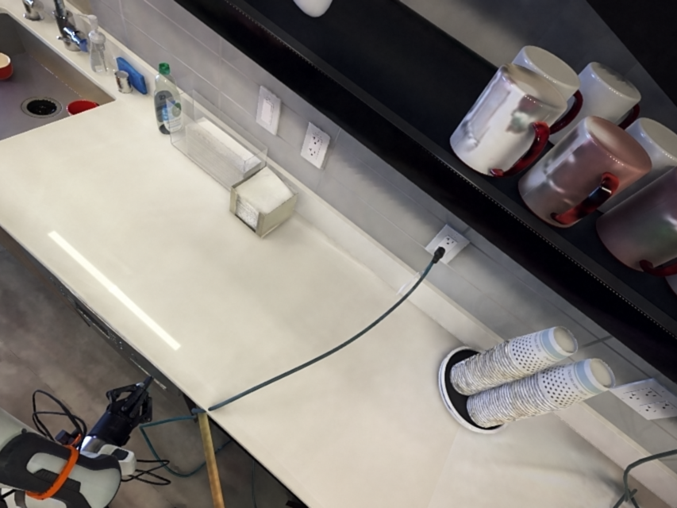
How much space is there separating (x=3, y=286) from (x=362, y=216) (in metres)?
1.66

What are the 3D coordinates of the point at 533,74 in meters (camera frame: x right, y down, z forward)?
(0.214, -0.197, 0.372)

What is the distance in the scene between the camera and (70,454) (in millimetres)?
549

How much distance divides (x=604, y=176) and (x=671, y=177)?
3.63 inches

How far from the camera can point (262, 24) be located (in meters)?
0.43

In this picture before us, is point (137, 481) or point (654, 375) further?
point (137, 481)

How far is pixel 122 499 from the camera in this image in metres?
1.29

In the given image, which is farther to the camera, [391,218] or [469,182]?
[391,218]

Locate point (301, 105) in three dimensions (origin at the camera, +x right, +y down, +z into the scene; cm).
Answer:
(-9.4, -38.1, 88.3)

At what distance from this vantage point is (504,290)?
0.87m

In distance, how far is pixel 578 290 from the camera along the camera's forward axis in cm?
38.8

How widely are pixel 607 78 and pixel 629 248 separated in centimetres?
23.5

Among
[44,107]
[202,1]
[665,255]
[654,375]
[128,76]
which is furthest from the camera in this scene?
[44,107]

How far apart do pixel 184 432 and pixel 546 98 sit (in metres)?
1.67

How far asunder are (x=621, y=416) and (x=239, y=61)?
1380 mm

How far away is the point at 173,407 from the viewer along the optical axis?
148.6 cm

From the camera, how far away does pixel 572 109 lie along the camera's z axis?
1.461 feet

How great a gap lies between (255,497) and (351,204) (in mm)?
1263

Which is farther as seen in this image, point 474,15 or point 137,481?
point 137,481

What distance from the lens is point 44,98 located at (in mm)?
1290

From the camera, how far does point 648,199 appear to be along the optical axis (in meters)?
0.37

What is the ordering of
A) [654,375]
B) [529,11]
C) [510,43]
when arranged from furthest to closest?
[654,375] → [510,43] → [529,11]

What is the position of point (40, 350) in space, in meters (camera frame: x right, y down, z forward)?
(-1.241, 0.402, 1.457)
